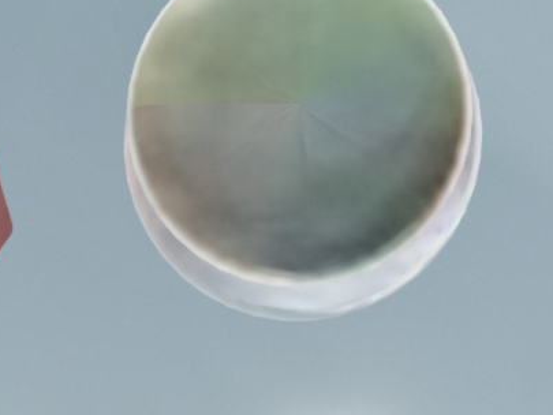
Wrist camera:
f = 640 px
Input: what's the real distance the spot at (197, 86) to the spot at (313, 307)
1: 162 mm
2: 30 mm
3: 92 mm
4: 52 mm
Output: 4: 52 mm
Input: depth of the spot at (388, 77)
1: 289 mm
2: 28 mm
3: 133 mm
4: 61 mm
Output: 4: 61 mm
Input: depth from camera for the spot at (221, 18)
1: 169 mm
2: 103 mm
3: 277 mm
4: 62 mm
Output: 4: 62 mm
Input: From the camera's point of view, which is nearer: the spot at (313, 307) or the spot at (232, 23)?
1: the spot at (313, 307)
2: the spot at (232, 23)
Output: 2: the spot at (232, 23)
